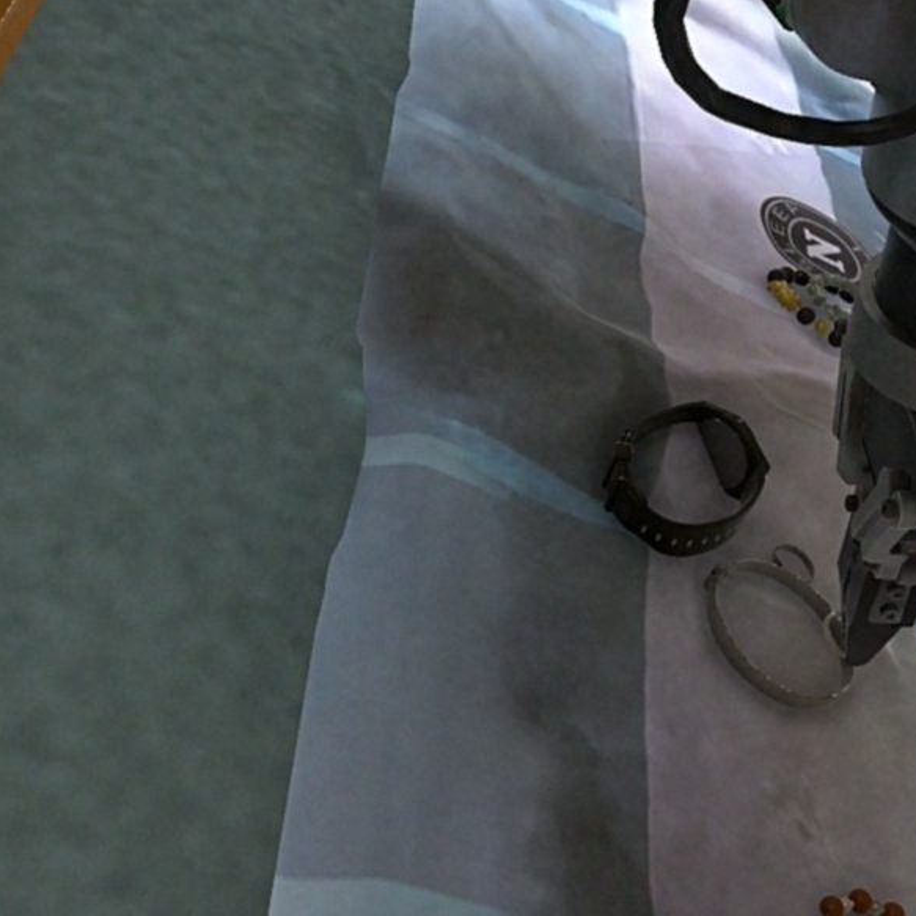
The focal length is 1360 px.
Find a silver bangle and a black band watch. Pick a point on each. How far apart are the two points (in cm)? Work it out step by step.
Silver bangle: at (795, 586), depth ≈ 50.7 cm
Black band watch: at (750, 462), depth ≈ 51.4 cm
Offset across the image ≈ 4.9 cm
Depth offset = 51.4 - 50.7 = 0.7 cm
Straight-line distance = √(offset across the image² + depth offset²) = √(4.9² + 0.7²) = 4.9 cm
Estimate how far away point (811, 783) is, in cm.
44.3
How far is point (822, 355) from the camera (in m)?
0.622
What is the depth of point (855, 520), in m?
0.395
